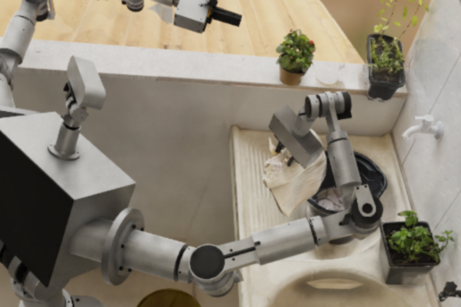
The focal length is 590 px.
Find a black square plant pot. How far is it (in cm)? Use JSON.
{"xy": [414, 250], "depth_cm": 153.5}
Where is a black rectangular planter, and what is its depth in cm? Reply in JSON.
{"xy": [383, 86], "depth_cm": 180.1}
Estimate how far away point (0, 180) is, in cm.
126.9
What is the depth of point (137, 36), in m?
2.525
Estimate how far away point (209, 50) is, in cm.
264.9
